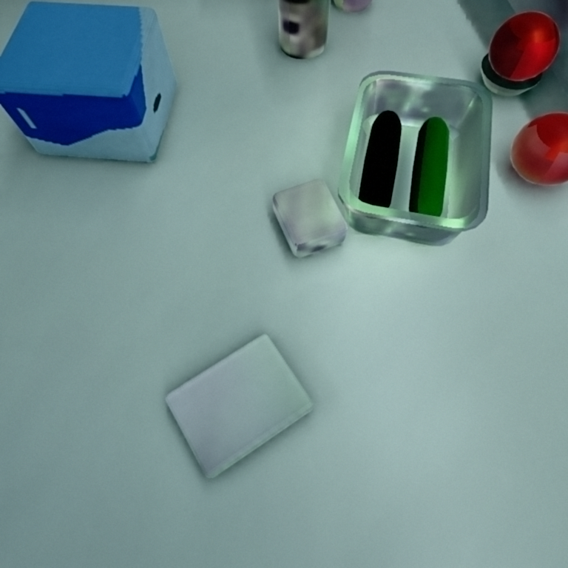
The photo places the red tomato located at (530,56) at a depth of 47.2 centimeters.
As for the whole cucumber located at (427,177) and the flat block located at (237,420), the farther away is the whole cucumber.
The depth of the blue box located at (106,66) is 42.4 centimeters.
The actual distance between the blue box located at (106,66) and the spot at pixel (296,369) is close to 34.7 centimeters.
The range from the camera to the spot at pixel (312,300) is 42.9 centimeters.
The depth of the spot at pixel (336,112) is 52.9 centimeters.
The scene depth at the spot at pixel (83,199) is 48.5 centimeters.
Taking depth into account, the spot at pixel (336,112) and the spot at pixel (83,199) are 31.5 centimeters apart.
